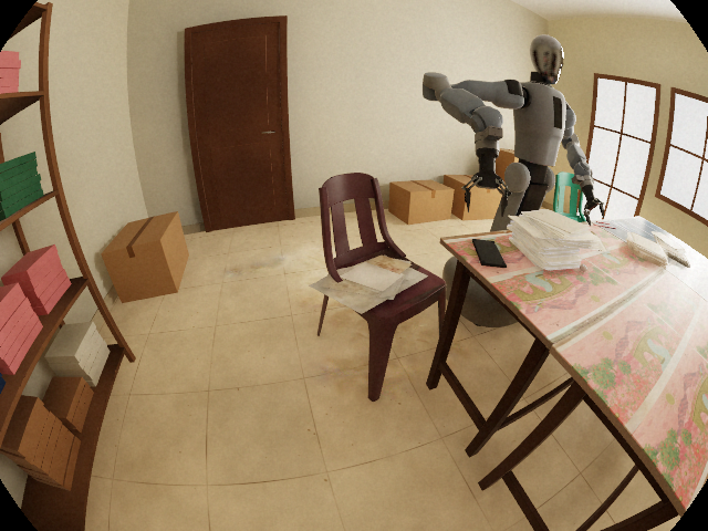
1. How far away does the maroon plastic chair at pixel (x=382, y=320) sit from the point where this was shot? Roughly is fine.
96 centimeters
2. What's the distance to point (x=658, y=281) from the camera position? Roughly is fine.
65 centimeters
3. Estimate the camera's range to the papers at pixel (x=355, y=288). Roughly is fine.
109 centimeters
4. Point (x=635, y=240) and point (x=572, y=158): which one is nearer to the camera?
point (x=635, y=240)
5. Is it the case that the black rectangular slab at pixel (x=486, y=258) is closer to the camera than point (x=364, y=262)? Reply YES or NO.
YES
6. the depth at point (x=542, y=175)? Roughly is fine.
109 centimeters
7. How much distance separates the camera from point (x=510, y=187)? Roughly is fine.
116 centimeters
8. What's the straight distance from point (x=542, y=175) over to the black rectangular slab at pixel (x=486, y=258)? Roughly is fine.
72 centimeters
